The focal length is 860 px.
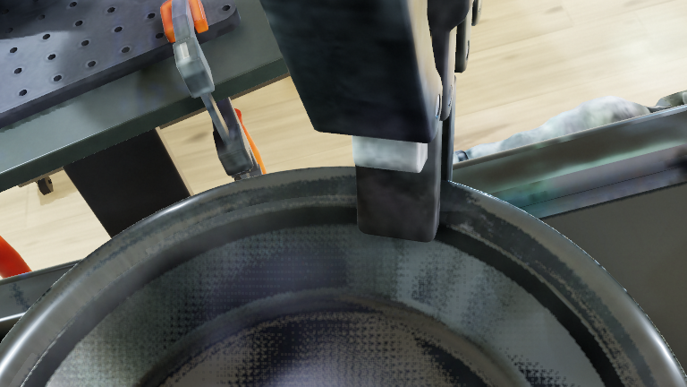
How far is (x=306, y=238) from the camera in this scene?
24.7 cm

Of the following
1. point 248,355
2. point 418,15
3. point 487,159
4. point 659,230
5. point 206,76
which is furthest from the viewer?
point 206,76

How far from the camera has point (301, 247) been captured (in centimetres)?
24.8

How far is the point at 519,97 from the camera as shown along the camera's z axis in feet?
5.185

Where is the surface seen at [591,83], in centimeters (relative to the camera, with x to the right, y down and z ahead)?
(45.3, -20.0, 156.9)

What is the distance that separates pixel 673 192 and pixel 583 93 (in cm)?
130.1

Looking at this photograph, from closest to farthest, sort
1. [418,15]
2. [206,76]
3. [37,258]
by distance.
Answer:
[418,15] < [206,76] < [37,258]

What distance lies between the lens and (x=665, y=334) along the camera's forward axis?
276 mm

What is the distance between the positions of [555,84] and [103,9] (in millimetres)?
1107

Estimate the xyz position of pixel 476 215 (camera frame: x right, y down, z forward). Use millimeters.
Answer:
(36, 6, 231)

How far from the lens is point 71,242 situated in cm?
155.8

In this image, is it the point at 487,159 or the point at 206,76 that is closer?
the point at 487,159

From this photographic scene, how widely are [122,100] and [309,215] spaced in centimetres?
37.8

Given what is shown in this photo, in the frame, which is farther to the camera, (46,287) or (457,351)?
(46,287)

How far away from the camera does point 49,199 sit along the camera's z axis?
1634 millimetres

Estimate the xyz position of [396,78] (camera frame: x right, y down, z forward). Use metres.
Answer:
(0.010, -0.022, 0.162)

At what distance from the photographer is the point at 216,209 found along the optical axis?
0.246 m

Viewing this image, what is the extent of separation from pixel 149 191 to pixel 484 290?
53.9 cm

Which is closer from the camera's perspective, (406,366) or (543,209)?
(406,366)

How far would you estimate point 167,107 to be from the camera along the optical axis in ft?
1.897

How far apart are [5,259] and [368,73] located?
23.67 inches

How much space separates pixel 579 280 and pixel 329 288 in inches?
2.85

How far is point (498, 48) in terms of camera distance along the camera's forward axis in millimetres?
1666
